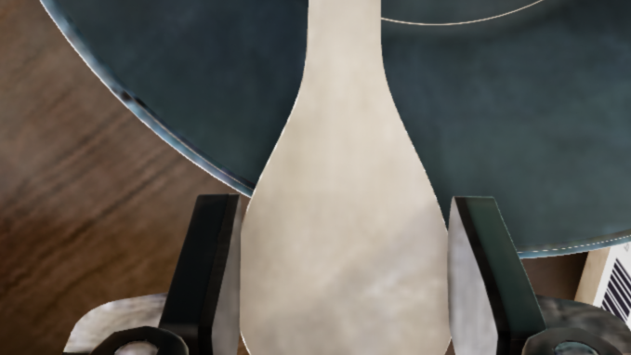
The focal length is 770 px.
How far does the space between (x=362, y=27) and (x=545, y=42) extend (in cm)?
7.2

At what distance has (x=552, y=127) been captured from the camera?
165 millimetres

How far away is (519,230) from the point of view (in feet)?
0.487

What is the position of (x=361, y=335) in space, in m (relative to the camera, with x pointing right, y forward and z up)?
(0.008, 0.132, -0.027)

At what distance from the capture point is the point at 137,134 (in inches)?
8.11

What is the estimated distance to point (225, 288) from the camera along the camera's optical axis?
0.353ft

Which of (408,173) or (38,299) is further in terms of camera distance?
(38,299)

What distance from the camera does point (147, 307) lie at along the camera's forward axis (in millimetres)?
104

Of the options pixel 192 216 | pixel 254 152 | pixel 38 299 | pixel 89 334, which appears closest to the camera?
pixel 89 334

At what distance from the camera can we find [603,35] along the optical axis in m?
0.177

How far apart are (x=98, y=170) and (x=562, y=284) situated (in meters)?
0.138

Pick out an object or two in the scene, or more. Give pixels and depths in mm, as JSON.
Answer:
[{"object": "spoon", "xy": [374, 305], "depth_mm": 134}]

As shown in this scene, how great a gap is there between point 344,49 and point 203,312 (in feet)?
0.175

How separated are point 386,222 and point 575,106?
0.195 ft

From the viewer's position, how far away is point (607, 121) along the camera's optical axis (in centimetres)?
16.2

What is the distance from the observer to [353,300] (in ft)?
0.440

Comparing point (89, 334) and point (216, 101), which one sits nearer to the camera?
point (89, 334)

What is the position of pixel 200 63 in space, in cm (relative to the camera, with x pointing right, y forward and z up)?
(-2.2, 14.9, 2.2)
